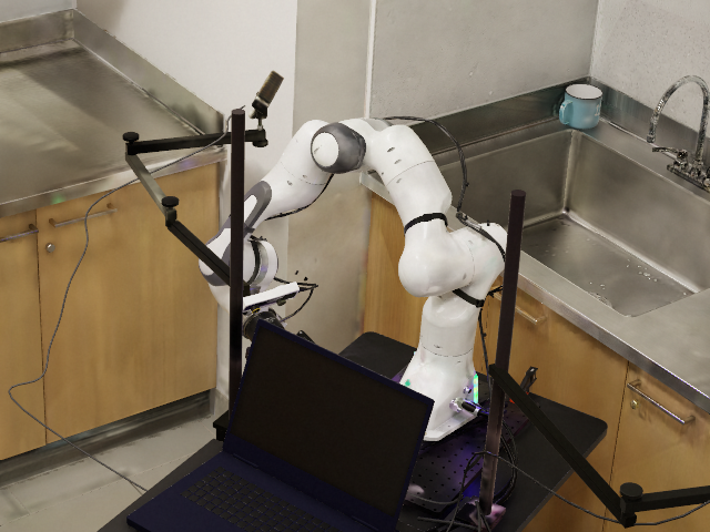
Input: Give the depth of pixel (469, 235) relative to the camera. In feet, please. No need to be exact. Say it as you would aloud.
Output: eleven feet
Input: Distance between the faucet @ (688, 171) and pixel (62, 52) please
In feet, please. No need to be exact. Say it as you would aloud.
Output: six feet
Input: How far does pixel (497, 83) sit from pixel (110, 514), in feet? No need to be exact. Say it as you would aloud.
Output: five feet
